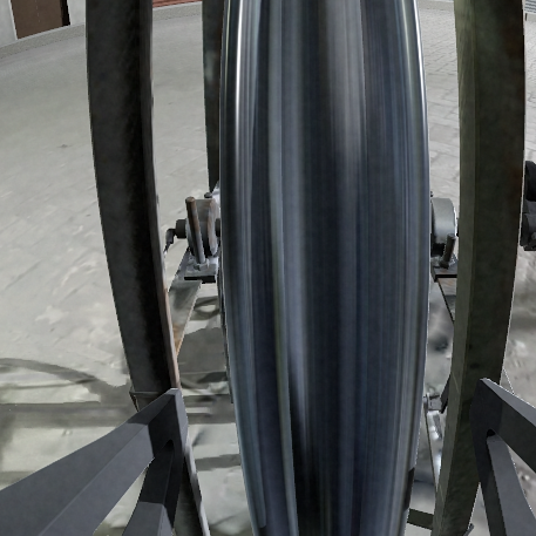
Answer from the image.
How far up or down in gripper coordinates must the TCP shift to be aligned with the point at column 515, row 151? 5.1 cm up.
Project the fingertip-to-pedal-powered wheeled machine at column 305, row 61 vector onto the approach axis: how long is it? Approximately 0.7 cm.
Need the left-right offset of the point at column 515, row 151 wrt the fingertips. 9.1 cm to the right.
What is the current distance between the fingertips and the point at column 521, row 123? Approximately 15.9 cm.
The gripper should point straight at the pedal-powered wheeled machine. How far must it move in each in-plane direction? 0.6 cm to the left, then 8.7 cm up.
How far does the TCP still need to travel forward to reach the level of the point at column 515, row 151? Approximately 11.2 cm.
